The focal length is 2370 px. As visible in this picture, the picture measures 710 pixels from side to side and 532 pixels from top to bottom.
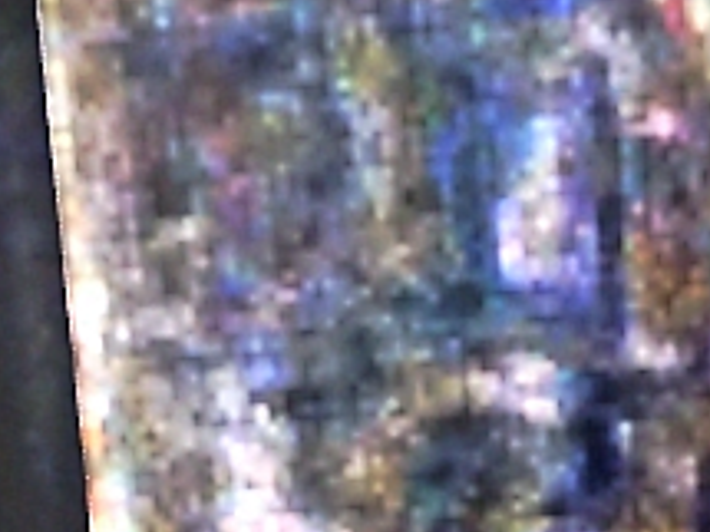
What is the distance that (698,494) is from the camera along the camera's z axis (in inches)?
4.94

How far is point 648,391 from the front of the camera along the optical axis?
0.407 ft

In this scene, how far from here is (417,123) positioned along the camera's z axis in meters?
0.12

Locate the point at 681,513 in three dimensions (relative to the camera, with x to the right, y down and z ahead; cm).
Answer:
(1.8, 1.3, 12.6)

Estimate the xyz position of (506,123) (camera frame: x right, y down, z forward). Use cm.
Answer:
(0.8, -0.7, 12.0)

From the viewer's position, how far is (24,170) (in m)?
0.13

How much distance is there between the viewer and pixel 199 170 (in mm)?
121

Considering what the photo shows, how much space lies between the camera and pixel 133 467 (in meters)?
0.12

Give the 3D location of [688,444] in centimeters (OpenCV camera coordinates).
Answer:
(1.8, 0.9, 12.5)

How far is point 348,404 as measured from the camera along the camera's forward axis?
124mm

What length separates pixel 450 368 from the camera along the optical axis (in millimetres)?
124

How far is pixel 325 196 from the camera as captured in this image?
121mm
